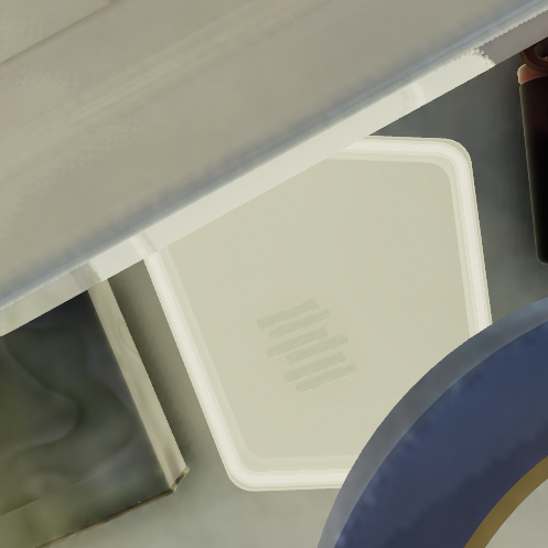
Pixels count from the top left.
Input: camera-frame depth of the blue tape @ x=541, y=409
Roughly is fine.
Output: Around 12cm.
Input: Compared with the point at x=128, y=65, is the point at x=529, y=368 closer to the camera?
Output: Yes.
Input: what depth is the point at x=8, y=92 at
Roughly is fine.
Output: Around 19cm.
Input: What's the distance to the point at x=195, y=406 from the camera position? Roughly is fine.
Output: Around 38cm.
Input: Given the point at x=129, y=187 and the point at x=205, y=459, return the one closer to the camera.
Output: The point at x=129, y=187.
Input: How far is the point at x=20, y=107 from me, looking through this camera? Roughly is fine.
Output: Around 19cm.
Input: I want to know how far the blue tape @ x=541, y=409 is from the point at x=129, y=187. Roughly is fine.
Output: Around 10cm.
